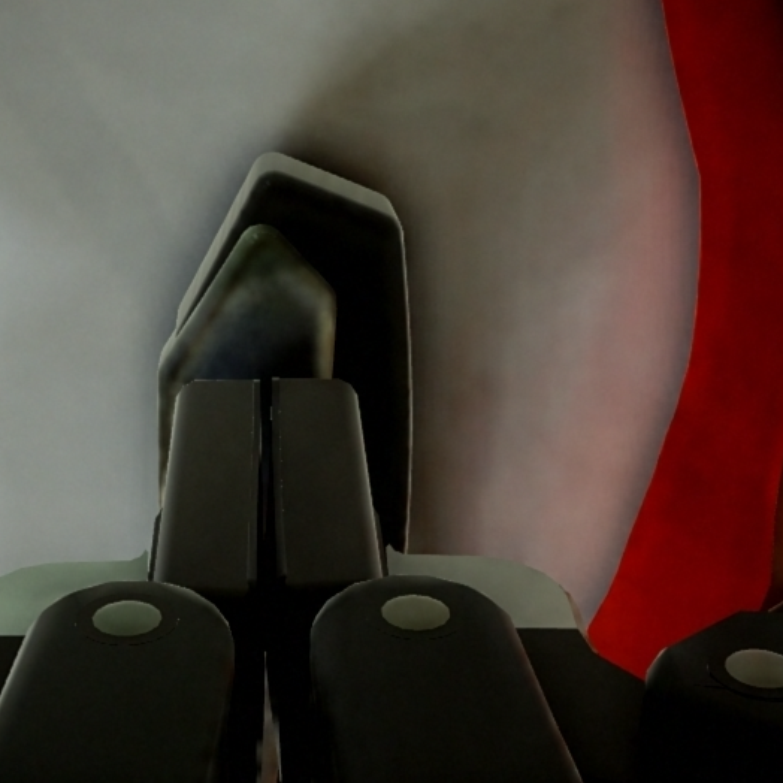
<question>to get to the surface at x=505, y=292, which way does the gripper go and how far on each axis
(in centimeters)</question>
<answer>Right by 2.4 centimetres, up by 0.8 centimetres, forward by 2.7 centimetres.</answer>
<question>From the jaws, how far left or right is the surface at x=511, y=472 in centimeters?</question>
<answer>Right by 2.5 centimetres.</answer>
<question>tcp to the surface at x=511, y=472 along the approach axis, how far
(in centimeters)</question>
<answer>2.5 centimetres.</answer>
